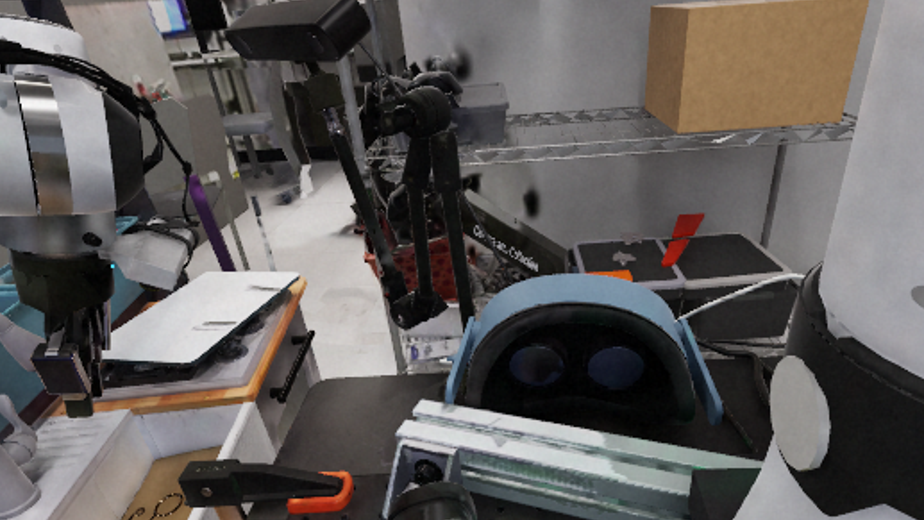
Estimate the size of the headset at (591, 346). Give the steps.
Real span ~ 17.5 cm
Edge pixels: (461, 339), (700, 353)
Span in the image = sqrt((700 - 461)**2 + (353 - 339)**2) = 239 px
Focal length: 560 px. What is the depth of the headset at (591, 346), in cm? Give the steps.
Depth = focal length * real span / span in the image = 560 * 17.5 / 239 = 41.0 cm
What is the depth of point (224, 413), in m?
0.78
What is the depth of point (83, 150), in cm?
38.4
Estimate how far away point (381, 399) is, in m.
0.49
